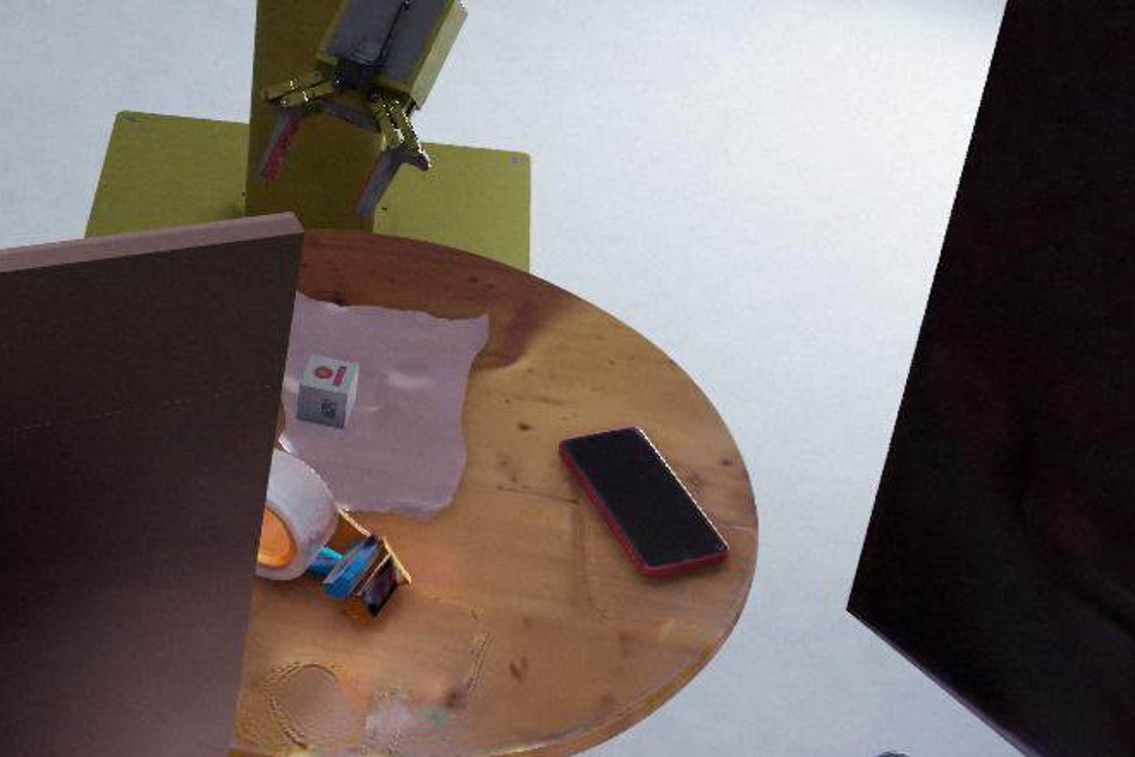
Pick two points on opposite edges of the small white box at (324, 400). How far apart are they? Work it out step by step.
True span ~ 5.6 cm
Endpoints: (320, 424), (334, 359)
Span in pixels = sqrt((334 - 320)**2 + (424 - 359)**2) = 66 px
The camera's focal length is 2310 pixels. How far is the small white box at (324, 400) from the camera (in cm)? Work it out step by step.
Distance = focal length * true span / span in pixels = 2310 * 5.6 / 66 = 196.0 cm
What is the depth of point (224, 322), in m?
0.762
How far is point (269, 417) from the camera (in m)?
0.805
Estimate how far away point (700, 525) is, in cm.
185.5
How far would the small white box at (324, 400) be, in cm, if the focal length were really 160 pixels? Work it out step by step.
Distance = focal length * true span / span in pixels = 160 * 5.6 / 66 = 13.6 cm
